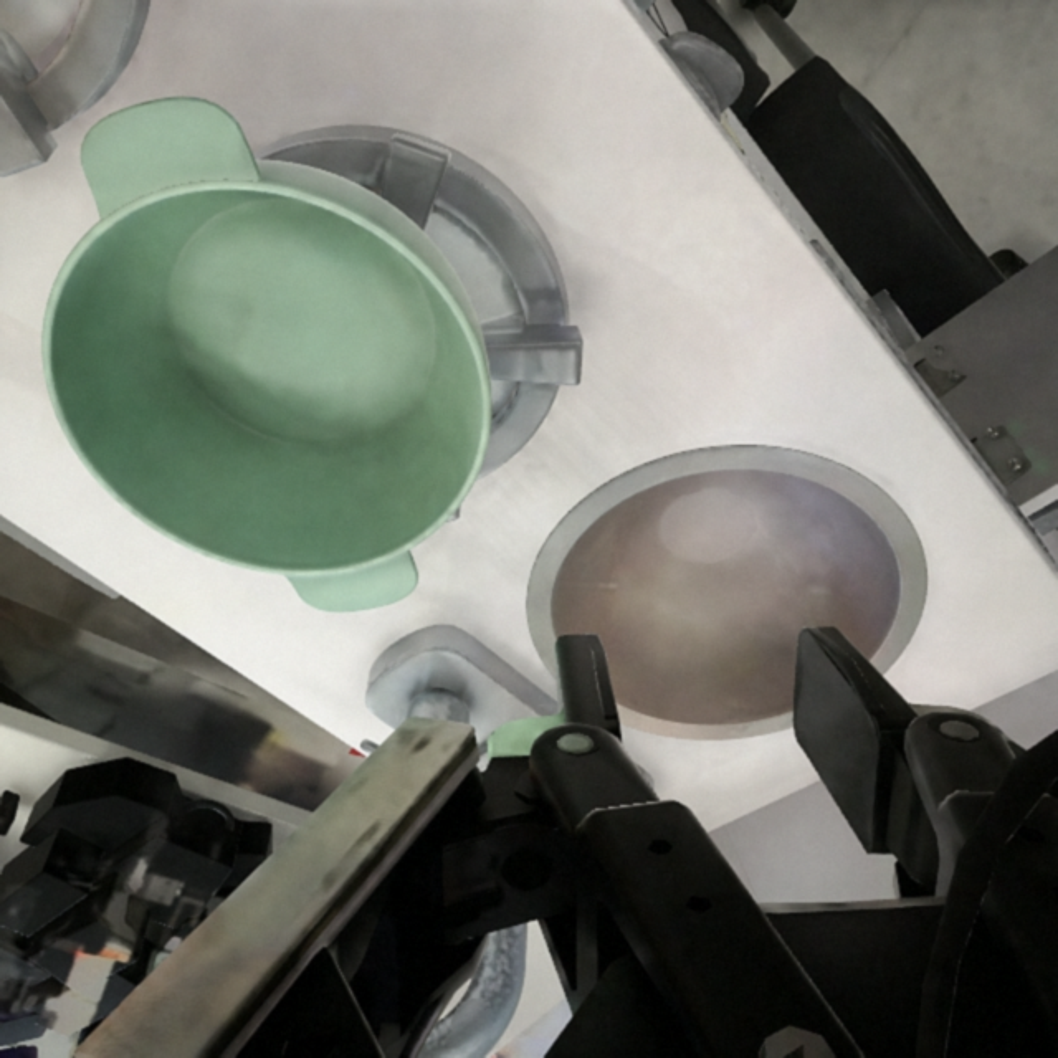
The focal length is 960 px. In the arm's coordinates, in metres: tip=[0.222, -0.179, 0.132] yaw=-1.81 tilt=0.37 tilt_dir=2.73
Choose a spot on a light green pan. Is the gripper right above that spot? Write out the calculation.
Light green pan: pixel (268, 291)
Spot straight below the gripper: (639, 271)
Offset right in the picture ≈ -0.113 m
Offset up in the picture ≈ 0.007 m (measured in the arm's xy plane; from this camera angle, the point appears below the landing spot)
Picture right, in the arm's axes = (cos(yaw), sin(yaw)) = (cos(-1.81), sin(-1.81)) = (-0.237, -0.972)
Picture up, in the arm's axes = (-sin(yaw), cos(yaw)) = (0.972, -0.237)
Move = offset right × picture right + offset up × picture up = -0.113 × (-0.237, -0.972) + 0.007 × (0.972, -0.237) = (0.034, 0.108) m
Target = tip + move = (0.222, -0.179) + (0.034, 0.108) = (0.256, -0.071) m
Length of the move = √(0.034² + 0.108²) = 0.113 m
Lined up (within 0.02 m)? 0.113 ≥ 0.02, so no
